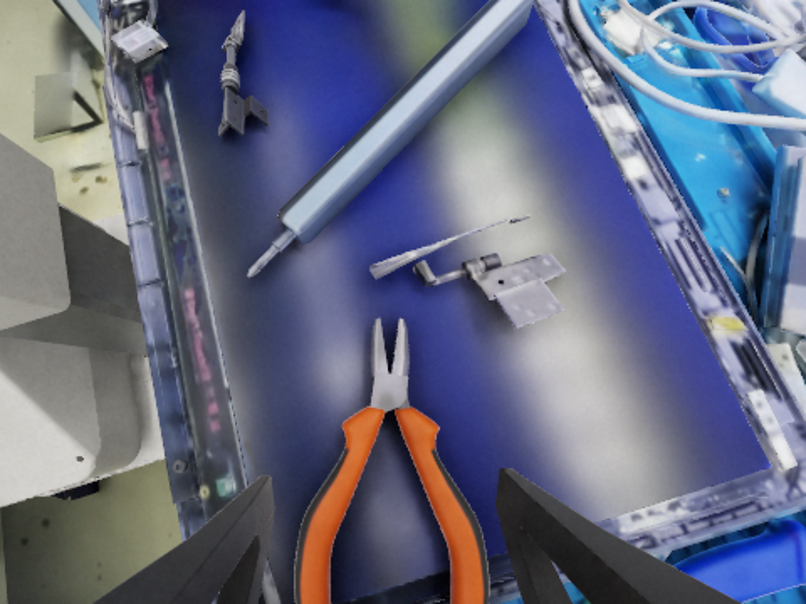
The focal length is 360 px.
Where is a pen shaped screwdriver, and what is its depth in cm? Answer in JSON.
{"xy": [298, 220], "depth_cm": 16.3}
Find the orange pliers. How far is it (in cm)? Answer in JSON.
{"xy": [329, 509], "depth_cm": 13.8}
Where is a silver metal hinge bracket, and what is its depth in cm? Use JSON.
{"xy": [230, 113], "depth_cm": 17.5}
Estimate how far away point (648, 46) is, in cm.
19.9
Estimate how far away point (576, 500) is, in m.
0.148
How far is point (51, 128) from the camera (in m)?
1.086
